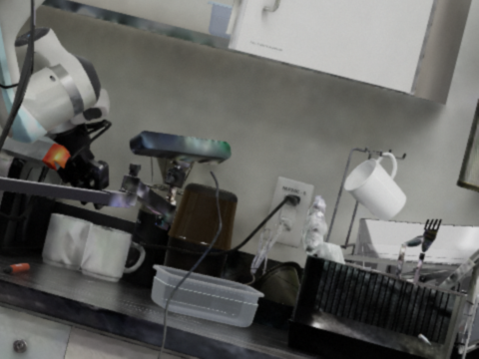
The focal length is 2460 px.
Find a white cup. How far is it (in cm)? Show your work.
Location: (110, 264)
Endpoints: (84, 248), (142, 262)
Span in the image = √((142 − 84)² + (262 − 248)²) = 60 px
Physical span ≈ 10.9 cm
Depth = focal length × physical span / span in the image = 2460 × 10.9 / 60 = 446.9 cm
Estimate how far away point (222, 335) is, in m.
4.000
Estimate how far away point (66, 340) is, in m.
4.000
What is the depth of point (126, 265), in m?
4.495
